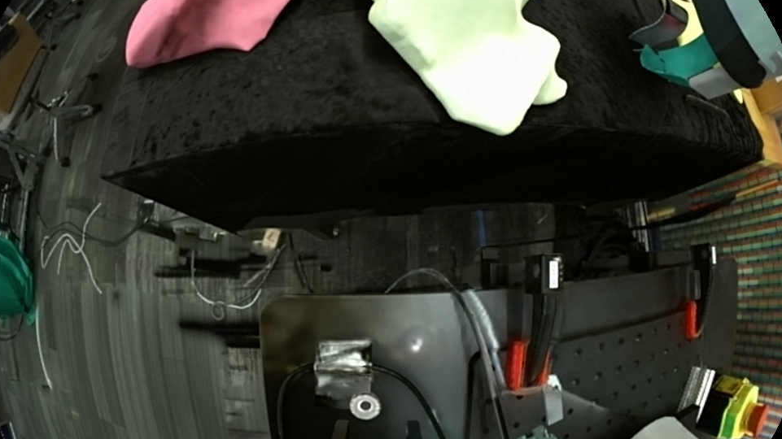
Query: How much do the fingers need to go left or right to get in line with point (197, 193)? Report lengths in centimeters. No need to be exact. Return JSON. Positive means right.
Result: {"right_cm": -18}
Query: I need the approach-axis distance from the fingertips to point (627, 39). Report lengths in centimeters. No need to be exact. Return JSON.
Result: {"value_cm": 4}
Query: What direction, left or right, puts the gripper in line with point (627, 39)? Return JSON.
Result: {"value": "right"}
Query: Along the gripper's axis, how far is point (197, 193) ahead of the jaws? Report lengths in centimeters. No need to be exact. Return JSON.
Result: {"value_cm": 11}
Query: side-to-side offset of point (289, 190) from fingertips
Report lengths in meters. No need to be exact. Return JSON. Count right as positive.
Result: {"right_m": -0.09}
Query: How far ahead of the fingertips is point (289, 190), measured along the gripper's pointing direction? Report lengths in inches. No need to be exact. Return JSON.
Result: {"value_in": 6}
